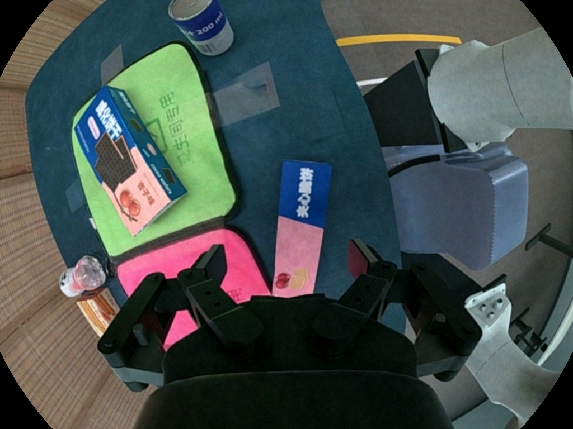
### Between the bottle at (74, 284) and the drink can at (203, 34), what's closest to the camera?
drink can

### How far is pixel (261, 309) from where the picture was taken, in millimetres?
77

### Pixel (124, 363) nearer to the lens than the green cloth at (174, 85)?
Yes

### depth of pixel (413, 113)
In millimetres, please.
306

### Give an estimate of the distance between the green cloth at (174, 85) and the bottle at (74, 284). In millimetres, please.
422

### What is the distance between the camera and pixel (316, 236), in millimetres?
254

